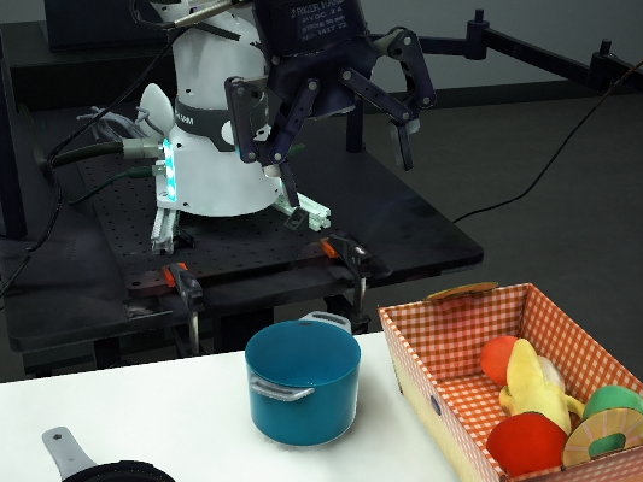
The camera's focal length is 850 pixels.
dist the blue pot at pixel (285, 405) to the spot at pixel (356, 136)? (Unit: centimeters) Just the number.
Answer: 70.2
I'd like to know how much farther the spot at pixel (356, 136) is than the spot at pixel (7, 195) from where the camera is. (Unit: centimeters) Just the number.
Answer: 31.6
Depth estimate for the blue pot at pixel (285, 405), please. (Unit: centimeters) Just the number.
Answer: 79.5
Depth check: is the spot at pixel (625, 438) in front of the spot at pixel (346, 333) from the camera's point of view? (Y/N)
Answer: Y
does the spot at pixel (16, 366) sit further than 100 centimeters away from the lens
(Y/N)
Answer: Y
